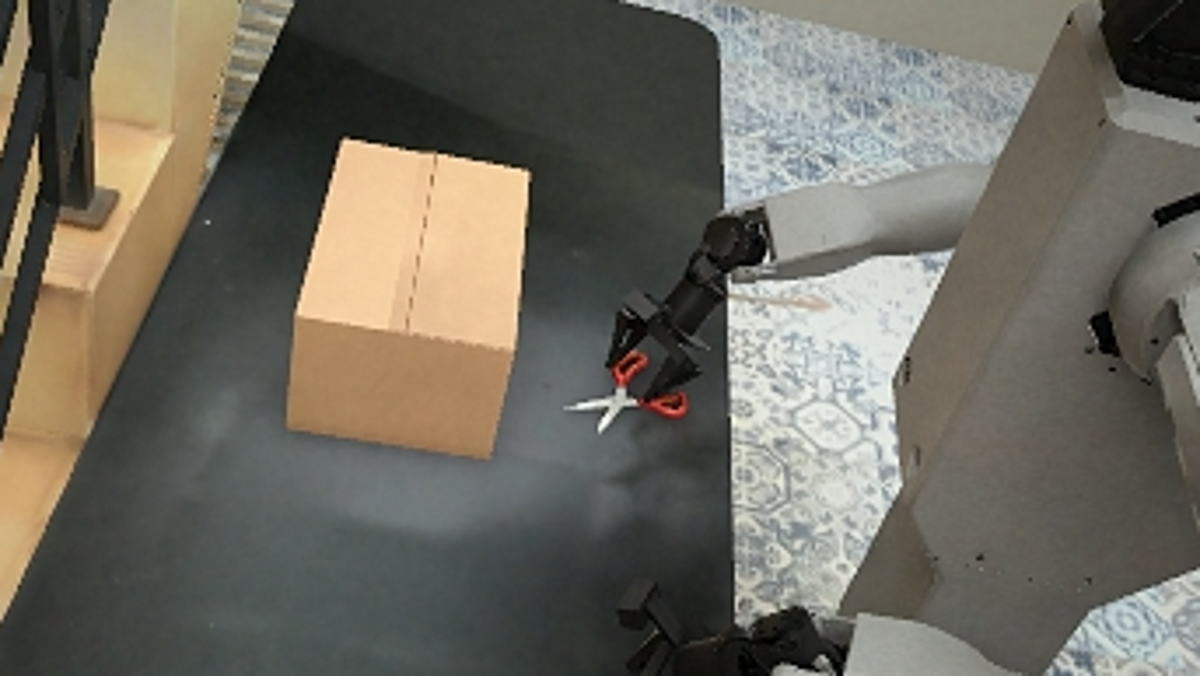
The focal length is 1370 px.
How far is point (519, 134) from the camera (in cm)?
213.2
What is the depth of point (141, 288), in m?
1.618
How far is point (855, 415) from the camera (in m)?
2.939
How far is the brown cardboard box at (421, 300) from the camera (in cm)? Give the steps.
True size ≈ 23.6 cm
Edges: (304, 282), (517, 315)
Size in the image = √((517 - 304)² + (315 - 282)²) = 216 px
Depth = focal length × true size / size in the image = 1370 × 23.6 / 216 = 149.7 cm
